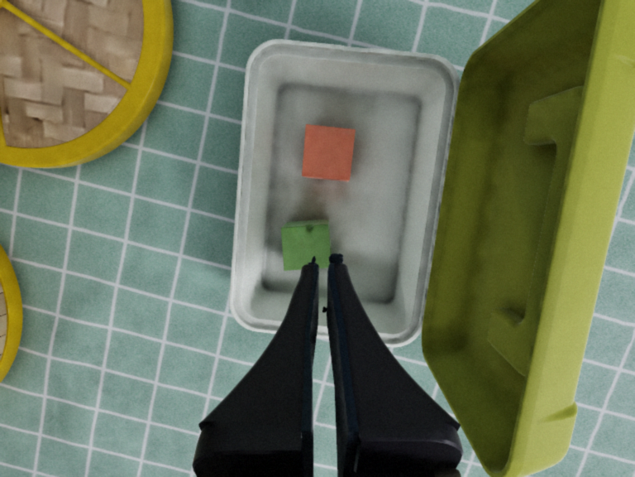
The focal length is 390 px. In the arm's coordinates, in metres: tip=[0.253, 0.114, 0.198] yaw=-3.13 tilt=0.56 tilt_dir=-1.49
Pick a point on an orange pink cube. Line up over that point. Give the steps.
Orange pink cube: at (331, 152)
Spot straight below the gripper: (328, 227)
Gap right in the picture ≈ 0.002 m
Gap up in the picture ≈ 0.053 m
Picture right, in the arm's axes = (cos(yaw), sin(yaw)) = (cos(-3.13), sin(-3.13)) = (-1.000, -0.012)
Picture up, in the arm's axes = (-sin(yaw), cos(yaw)) = (0.012, -1.000)
Move = gap right · picture right + gap up · picture up = 0.002 · (-1.000, -0.012) + 0.053 · (0.012, -1.000) = (-0.001, -0.053) m
New position = tip + move = (0.253, 0.114) + (-0.001, -0.053) = (0.252, 0.061) m
Distance to move = √((-0.001)² + (-0.053)²) = 0.053 m
Lined up to begin with (within 0.02 m)? 0.053 ≥ 0.02, so no
